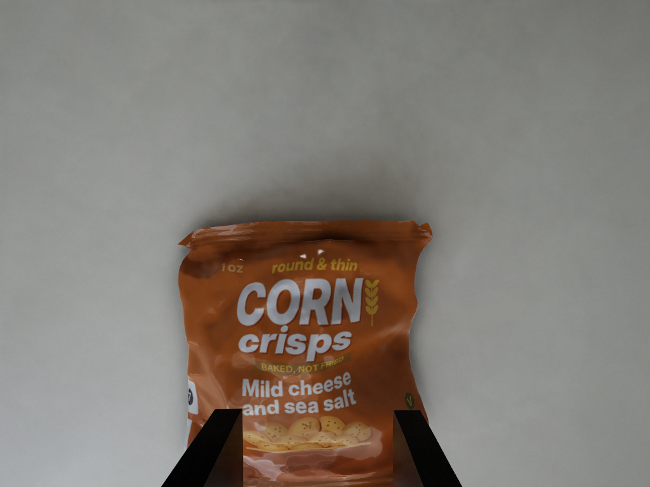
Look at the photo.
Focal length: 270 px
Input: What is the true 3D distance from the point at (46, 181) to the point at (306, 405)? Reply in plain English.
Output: Roughly 19.7 centimetres.
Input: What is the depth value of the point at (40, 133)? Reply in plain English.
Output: 15.8 centimetres or so.
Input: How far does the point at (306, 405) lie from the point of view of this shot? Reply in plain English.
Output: 13.1 centimetres from the camera.
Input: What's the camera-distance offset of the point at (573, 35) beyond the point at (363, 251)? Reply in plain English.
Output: My estimate is 3.2 centimetres.
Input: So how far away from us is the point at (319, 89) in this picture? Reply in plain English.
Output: Somewhere near 16.2 centimetres.
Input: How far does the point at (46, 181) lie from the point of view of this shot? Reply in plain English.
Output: Around 15.9 centimetres.
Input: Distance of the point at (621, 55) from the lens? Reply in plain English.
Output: Roughly 16.8 centimetres from the viewpoint.
